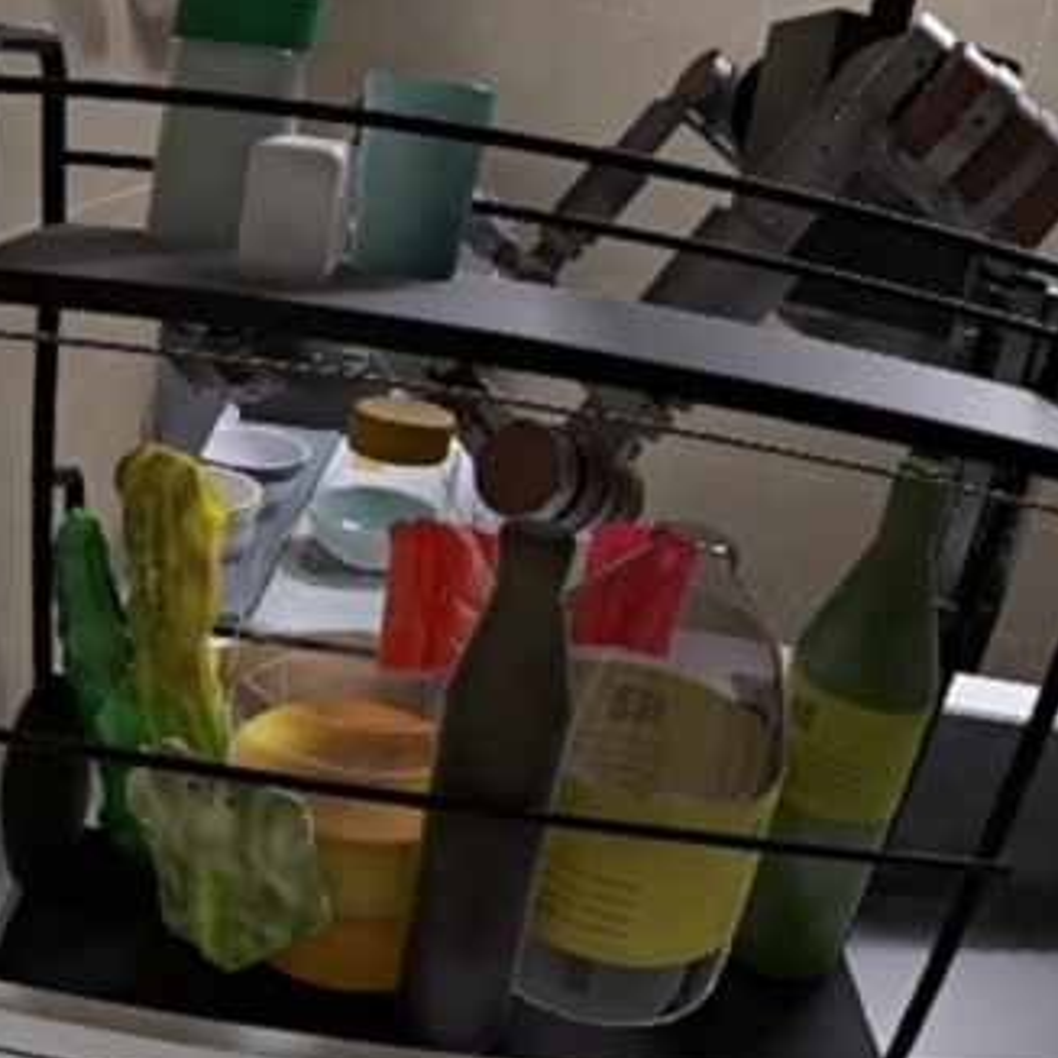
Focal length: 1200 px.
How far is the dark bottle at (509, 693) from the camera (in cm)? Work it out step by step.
Physical size: about 10.7 cm
Opposite edges: (492, 801), (539, 517)
Size in the image = sqrt((539 - 492)^2 + (801 - 517)^2) = 288 px
Distance from the camera = focal length * physical size / size in the image = 1200 * 10.7 / 288 = 44.6 cm
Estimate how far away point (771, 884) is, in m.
0.58
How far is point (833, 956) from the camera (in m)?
0.60
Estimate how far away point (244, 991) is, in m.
0.52
